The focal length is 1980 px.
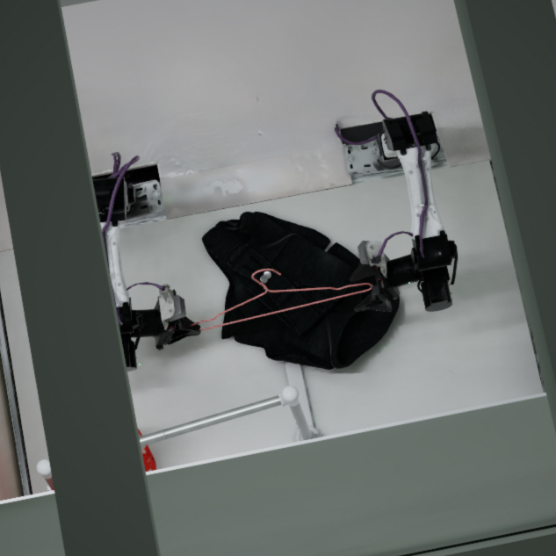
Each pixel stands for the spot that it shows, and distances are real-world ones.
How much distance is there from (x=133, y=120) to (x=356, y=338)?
70.0cm

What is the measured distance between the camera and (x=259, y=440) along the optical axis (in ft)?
13.781

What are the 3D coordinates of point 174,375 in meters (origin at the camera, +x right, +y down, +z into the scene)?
(-0.221, 0.208, 4.239)

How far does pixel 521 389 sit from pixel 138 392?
81.6cm

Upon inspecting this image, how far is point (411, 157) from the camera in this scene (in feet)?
12.723

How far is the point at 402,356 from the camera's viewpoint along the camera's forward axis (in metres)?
4.243

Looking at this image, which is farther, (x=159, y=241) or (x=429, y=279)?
(x=159, y=241)

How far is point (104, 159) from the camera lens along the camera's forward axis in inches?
171.77

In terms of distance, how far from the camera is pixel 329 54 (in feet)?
14.497

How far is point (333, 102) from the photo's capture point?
4.390 m

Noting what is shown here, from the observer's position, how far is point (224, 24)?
4.441 meters

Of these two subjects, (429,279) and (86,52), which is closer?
(429,279)

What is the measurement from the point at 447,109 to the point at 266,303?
599mm

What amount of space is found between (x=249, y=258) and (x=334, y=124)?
37.5cm

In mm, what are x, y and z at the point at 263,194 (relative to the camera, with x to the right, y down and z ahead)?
(-33, -182, 4337)

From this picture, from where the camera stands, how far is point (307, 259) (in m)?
4.232

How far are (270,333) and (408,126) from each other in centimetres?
59.7

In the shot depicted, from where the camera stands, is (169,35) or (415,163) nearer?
(415,163)

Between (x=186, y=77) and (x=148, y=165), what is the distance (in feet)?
0.717

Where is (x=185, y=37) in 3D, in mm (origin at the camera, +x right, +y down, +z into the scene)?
(-206, -537, 4434)

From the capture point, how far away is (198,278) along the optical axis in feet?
14.088
